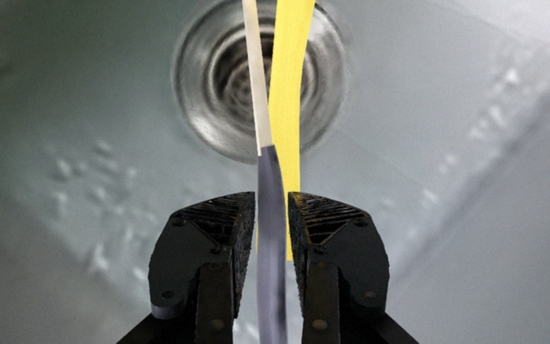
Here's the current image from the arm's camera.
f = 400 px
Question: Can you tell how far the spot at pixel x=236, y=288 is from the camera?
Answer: 13.0 cm.

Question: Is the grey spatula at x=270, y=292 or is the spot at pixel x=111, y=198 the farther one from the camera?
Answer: The spot at pixel x=111, y=198.

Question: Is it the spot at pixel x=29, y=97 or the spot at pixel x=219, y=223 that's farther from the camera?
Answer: The spot at pixel x=29, y=97.

